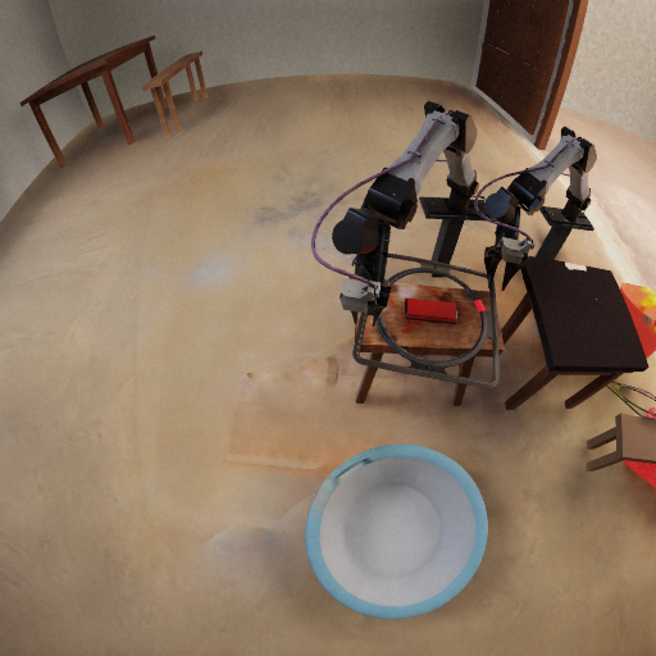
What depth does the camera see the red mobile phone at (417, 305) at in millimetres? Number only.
725

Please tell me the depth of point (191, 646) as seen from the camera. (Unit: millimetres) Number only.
542

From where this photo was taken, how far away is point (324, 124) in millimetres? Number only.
1956

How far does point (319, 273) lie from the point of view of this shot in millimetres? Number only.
1214

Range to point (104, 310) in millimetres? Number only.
1158

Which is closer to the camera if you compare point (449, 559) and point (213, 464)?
point (449, 559)

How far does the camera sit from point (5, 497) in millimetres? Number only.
709

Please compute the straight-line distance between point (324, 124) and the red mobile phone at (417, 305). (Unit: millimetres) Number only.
1813

